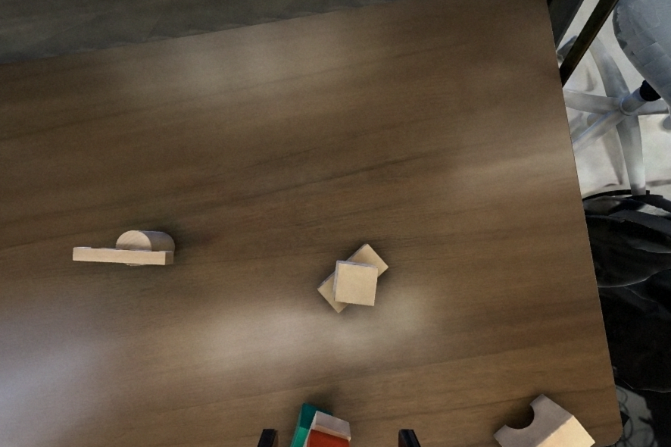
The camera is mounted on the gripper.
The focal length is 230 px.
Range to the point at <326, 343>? About 220 millimeters
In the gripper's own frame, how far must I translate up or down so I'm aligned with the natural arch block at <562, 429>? Down 51 millimeters
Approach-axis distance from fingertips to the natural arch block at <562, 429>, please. About 71 millimeters
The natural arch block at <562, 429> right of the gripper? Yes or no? Yes
